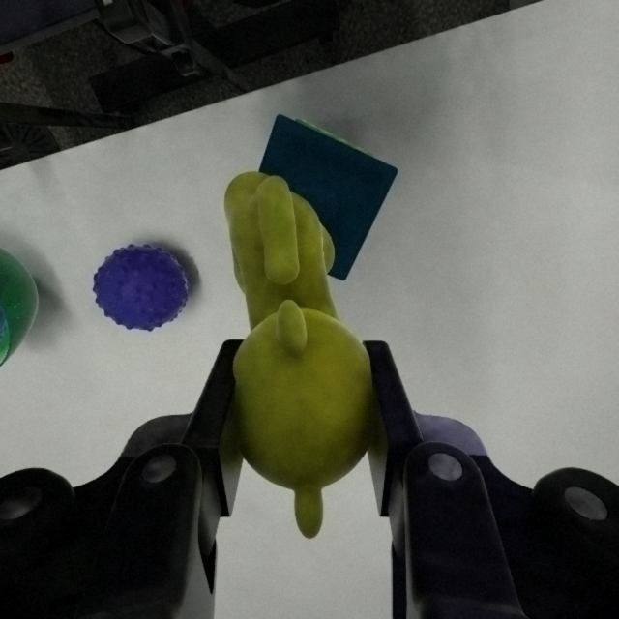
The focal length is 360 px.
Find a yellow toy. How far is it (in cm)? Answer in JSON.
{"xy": [307, 444], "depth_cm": 7.1}
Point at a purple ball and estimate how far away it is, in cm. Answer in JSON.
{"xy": [157, 275], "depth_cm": 32.8}
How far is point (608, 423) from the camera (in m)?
0.479
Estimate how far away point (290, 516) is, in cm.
57.3
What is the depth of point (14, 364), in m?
0.453
